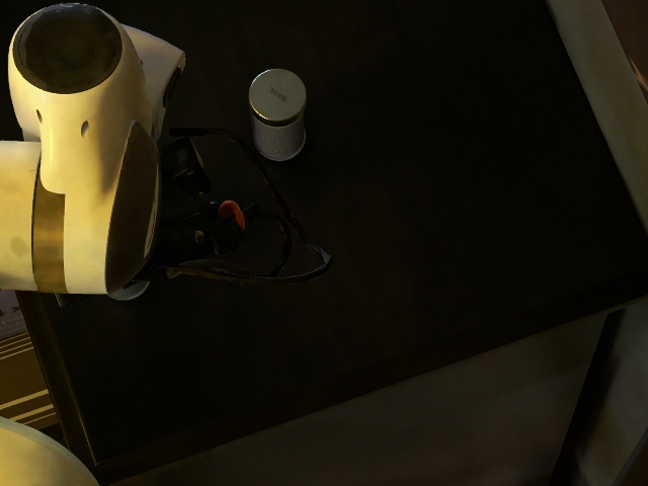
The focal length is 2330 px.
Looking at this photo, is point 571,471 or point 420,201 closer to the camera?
point 420,201

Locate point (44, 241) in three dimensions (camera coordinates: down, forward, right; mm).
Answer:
(-1, 1454, -175)

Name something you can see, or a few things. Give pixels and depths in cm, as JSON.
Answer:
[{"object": "clear jar", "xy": [278, 151], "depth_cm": 187.1}]

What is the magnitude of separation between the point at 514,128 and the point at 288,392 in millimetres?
291

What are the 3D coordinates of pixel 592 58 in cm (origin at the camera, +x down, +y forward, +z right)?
(-14.7, 185.7, 21.4)

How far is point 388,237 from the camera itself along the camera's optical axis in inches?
73.81

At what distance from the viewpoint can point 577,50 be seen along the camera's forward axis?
1897 millimetres

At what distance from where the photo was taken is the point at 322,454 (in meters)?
2.06

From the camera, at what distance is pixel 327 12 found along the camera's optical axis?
1.94 metres

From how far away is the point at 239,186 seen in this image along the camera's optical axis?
189.1 cm

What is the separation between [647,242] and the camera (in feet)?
6.14

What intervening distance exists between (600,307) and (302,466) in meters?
0.36

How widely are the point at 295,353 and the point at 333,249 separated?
0.305 feet

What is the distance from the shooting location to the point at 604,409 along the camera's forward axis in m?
2.26

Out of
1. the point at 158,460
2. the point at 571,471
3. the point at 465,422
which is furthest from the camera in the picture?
the point at 571,471

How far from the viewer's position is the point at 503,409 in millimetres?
2150

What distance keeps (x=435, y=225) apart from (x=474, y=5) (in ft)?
0.65

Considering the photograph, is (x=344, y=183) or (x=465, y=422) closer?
(x=344, y=183)
